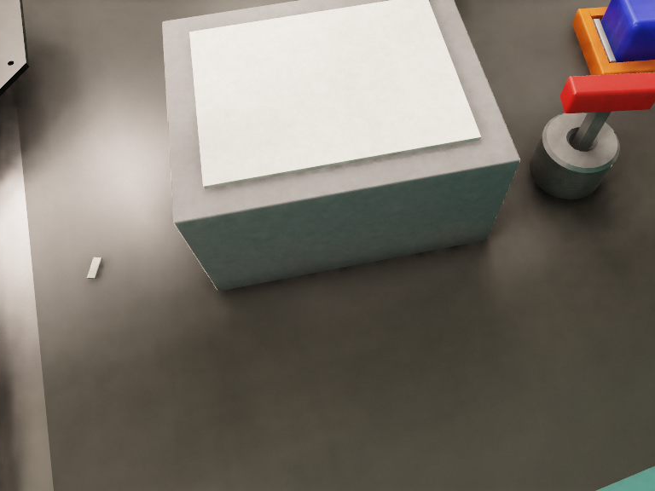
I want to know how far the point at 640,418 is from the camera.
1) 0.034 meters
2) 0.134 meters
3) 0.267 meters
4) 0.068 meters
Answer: 3) 0.267 meters
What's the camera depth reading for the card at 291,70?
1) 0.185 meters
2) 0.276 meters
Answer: 2) 0.276 meters
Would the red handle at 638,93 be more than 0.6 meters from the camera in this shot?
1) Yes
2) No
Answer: 2) No
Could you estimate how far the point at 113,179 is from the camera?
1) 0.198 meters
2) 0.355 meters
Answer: 2) 0.355 meters
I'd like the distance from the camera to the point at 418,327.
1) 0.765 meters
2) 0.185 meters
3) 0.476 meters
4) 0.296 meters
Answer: 4) 0.296 meters
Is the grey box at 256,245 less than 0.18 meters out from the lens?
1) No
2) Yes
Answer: 1) No
